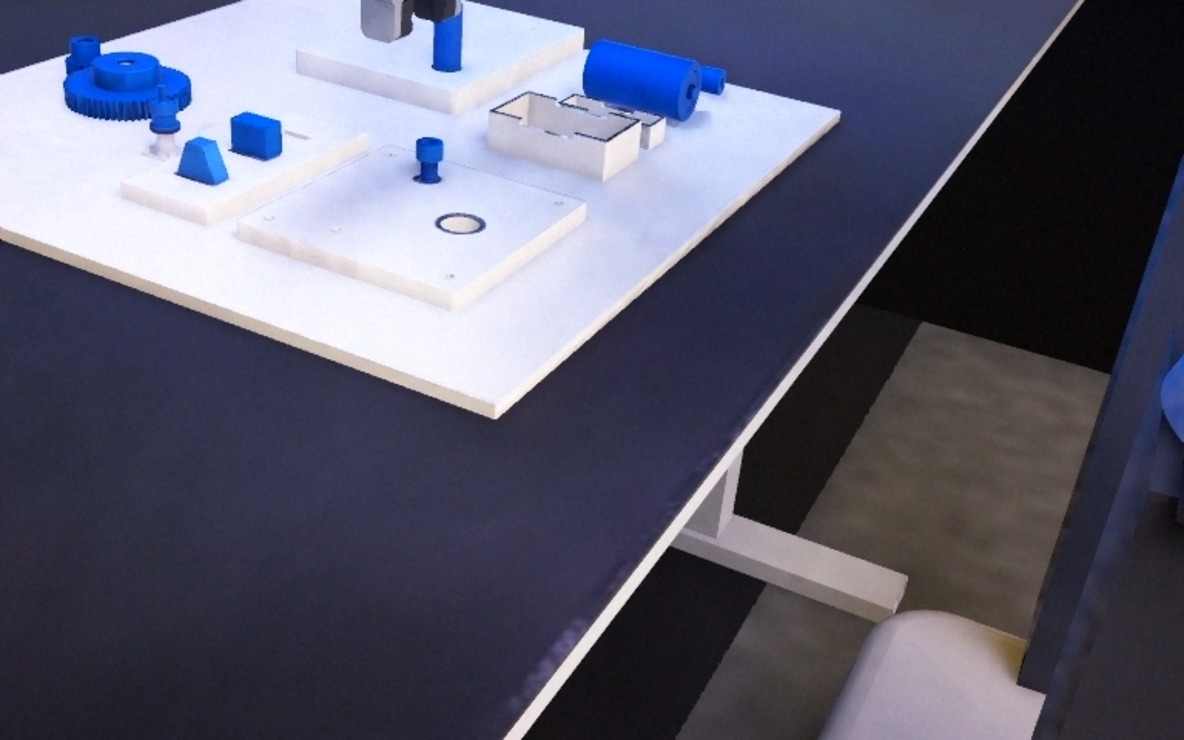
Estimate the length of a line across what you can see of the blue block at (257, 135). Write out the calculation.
Actual size ≈ 2.4 cm
Edge pixels: (231, 128), (281, 142)
Apparent size = √((281 - 231)² + (142 - 128)²) = 52 px
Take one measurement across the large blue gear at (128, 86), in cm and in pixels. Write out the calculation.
Actual size ≈ 6.1 cm
Edge pixels: (63, 86), (190, 86)
Apparent size = 190 - 63 = 127 px
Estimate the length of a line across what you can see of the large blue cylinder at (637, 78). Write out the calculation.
Actual size ≈ 6.5 cm
Edge pixels: (584, 65), (699, 94)
Apparent size = √((699 - 584)² + (94 - 65)²) = 119 px
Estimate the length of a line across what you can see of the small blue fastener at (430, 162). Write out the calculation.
Actual size ≈ 2.1 cm
Edge pixels: (430, 137), (430, 183)
Apparent size = 183 - 137 = 46 px
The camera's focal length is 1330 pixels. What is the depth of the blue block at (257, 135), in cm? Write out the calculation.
Depth = focal length · actual size / apparent size = 1330 · 2.4 / 52 = 61.4 cm
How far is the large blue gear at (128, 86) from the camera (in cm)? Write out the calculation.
Depth = focal length · actual size / apparent size = 1330 · 6.1 / 127 = 63.9 cm
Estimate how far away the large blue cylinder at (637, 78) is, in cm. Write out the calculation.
Depth = focal length · actual size / apparent size = 1330 · 6.5 / 119 = 72.6 cm
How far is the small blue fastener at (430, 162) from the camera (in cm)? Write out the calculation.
Depth = focal length · actual size / apparent size = 1330 · 2.1 / 46 = 60.7 cm
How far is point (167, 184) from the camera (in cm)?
58.2
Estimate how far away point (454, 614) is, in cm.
38.1
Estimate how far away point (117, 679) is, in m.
0.348
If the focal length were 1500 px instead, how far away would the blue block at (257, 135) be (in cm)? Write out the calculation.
Depth = focal length · actual size / apparent size = 1500 · 2.4 / 52 = 69.2 cm
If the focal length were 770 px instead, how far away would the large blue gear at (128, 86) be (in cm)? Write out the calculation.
Depth = focal length · actual size / apparent size = 770 · 6.1 / 127 = 37.0 cm
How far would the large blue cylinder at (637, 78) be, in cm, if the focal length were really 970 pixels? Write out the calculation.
Depth = focal length · actual size / apparent size = 970 · 6.5 / 119 = 53.0 cm
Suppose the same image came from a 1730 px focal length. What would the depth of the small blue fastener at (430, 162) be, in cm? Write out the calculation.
Depth = focal length · actual size / apparent size = 1730 · 2.1 / 46 = 79.0 cm
